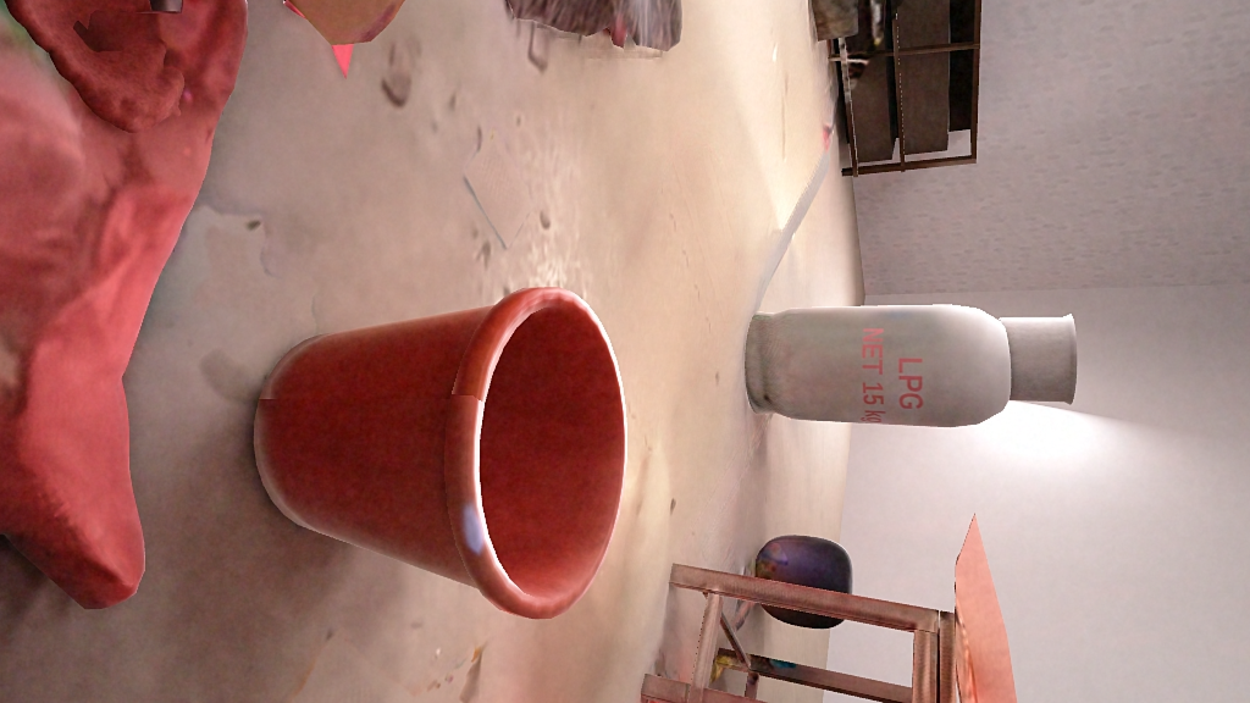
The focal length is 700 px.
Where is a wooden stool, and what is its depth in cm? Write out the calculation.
Pixel: (923, 690)
Opposite edges: (699, 638), (955, 683)
Span in pixels = √((955 − 699)² + (683 − 638)²) = 260 px
Real span ≈ 39.1 cm
Depth = focal length × real span / span in pixels = 700 × 39.1 / 260 = 105.3 cm
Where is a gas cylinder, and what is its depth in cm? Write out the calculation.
Pixel: (901, 377)
Opposite edges: (910, 305), (910, 425)
Span in pixels = 425 − 305 = 120 px
Real span ≈ 28.6 cm
Depth = focal length × real span / span in pixels = 700 × 28.6 / 120 = 166.8 cm
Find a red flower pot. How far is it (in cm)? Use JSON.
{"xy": [344, 433], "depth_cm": 46.4}
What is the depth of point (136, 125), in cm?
41.7
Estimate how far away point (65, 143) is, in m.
0.373
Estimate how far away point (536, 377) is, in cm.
59.7
